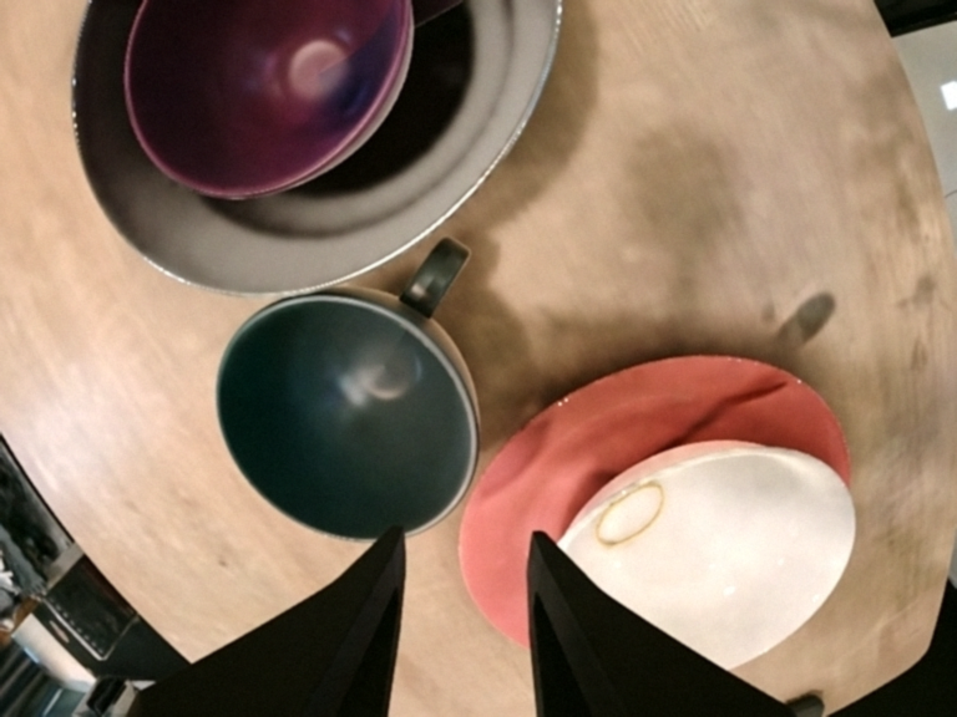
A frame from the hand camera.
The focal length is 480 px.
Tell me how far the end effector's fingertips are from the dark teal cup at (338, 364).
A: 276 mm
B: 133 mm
B
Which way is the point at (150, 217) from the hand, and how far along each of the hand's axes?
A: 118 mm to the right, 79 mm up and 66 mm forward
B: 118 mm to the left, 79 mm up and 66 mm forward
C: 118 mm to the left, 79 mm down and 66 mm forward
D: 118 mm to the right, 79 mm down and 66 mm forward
B
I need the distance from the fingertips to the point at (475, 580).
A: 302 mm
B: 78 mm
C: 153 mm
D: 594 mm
C
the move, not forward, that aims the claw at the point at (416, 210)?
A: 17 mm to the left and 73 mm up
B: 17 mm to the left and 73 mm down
A
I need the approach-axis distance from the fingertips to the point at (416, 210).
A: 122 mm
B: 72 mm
B
